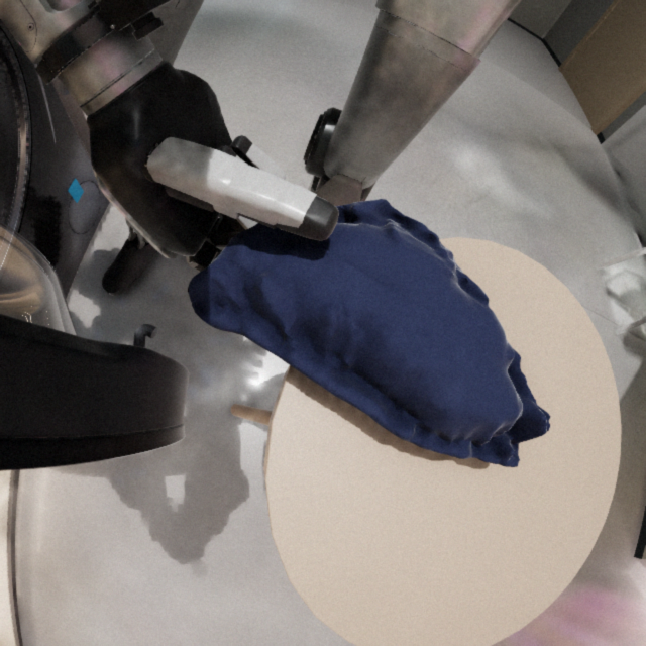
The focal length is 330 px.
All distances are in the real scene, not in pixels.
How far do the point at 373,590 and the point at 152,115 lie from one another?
28.9 cm

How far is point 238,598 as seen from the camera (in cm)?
49.2

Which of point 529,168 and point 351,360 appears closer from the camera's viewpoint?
point 351,360

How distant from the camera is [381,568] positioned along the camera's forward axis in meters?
0.161

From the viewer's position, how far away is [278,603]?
503 mm

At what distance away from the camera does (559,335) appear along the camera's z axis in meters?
0.235

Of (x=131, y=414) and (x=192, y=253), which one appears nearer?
(x=131, y=414)

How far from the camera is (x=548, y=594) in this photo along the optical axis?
6.67 inches

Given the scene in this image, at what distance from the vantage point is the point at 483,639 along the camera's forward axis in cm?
15.2

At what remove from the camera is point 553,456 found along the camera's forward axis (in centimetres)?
20.3

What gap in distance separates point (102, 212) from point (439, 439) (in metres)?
0.806

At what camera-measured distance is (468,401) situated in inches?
5.44

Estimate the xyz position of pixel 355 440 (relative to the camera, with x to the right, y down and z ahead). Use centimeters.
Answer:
(1.9, 6.7, 18.1)

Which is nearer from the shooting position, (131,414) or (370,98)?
(131,414)

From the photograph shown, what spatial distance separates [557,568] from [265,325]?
0.310 metres

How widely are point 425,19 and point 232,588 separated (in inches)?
33.20

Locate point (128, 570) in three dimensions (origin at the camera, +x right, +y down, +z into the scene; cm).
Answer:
(-39.5, 50.4, 46.0)

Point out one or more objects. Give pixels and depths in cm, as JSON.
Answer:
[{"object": "dark blue clothes", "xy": [405, 348], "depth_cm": 14.1}]
